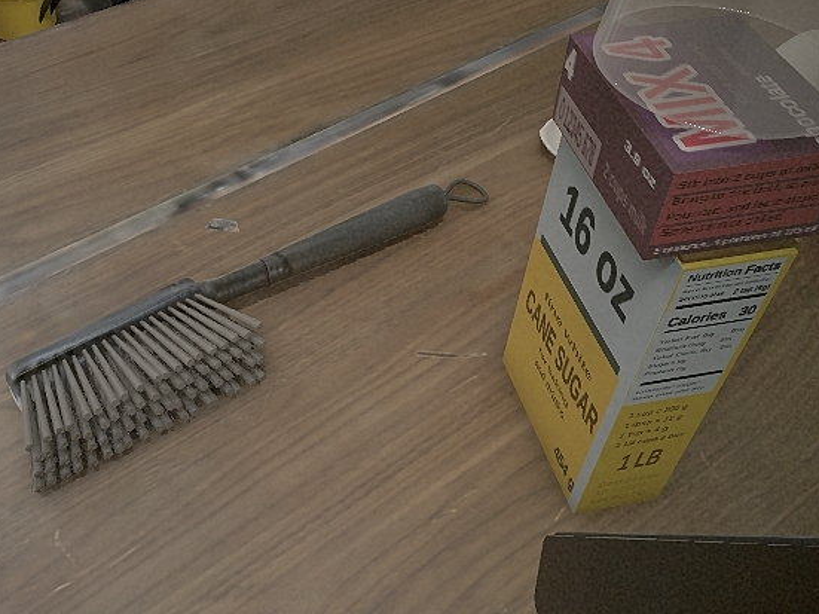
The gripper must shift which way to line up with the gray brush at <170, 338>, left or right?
left
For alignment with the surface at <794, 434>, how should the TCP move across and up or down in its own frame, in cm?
26 right, 18 down
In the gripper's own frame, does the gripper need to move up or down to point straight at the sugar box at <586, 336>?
down
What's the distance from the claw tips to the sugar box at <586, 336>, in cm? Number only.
29
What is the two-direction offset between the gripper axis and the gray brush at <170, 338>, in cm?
6 left, 15 down
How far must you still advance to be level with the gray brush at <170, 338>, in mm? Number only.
319
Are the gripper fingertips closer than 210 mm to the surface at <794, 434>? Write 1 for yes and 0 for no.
0
